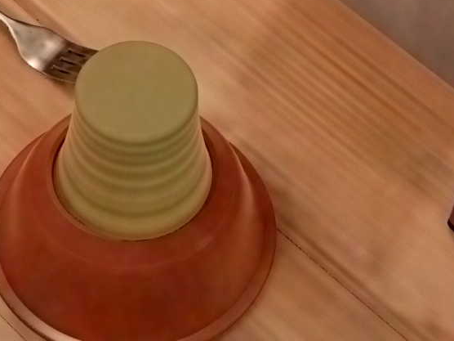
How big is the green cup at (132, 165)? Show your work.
Actual size ≈ 10.4 cm
Edges: (111, 45), (145, 239)
Size in the image = √((145 - 111)² + (239 - 45)²) = 197 px
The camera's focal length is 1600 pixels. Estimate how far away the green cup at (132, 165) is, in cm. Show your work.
Depth = focal length × actual size / size in the image = 1600 × 10.4 / 197 = 84.5 cm
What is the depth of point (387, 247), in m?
0.900
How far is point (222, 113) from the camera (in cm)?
95.0
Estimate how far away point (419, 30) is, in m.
1.264
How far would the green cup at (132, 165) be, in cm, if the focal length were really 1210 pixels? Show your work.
Depth = focal length × actual size / size in the image = 1210 × 10.4 / 197 = 63.9 cm
